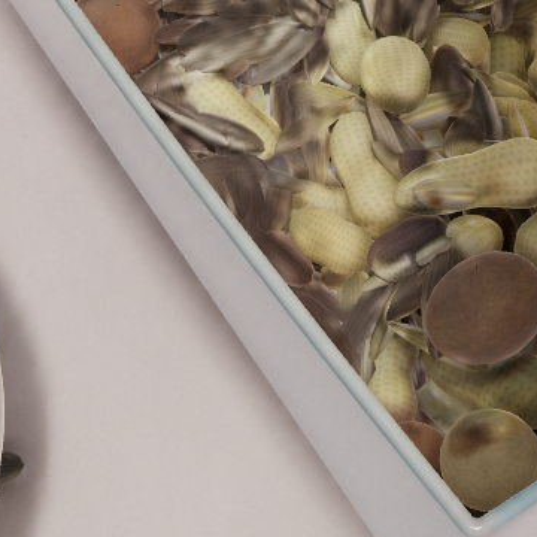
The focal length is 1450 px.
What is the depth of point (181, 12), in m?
0.308
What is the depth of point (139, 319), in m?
0.317
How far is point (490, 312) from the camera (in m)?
0.259
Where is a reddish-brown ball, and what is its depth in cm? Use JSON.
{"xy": [491, 285], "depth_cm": 26.1}
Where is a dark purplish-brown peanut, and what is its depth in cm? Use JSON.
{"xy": [393, 243], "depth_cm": 27.6}
